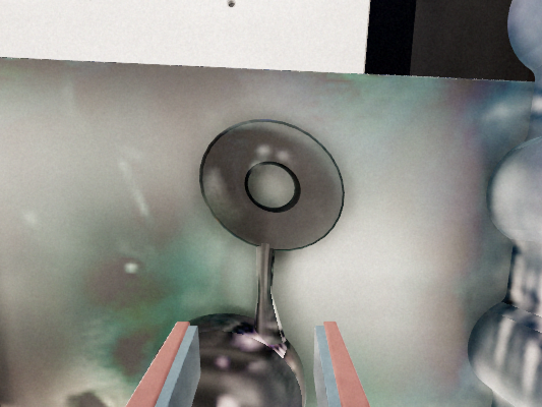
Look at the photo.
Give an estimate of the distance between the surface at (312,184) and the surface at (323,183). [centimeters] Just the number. 0.5
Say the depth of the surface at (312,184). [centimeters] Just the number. 16.5
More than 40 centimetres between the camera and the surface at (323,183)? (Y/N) N
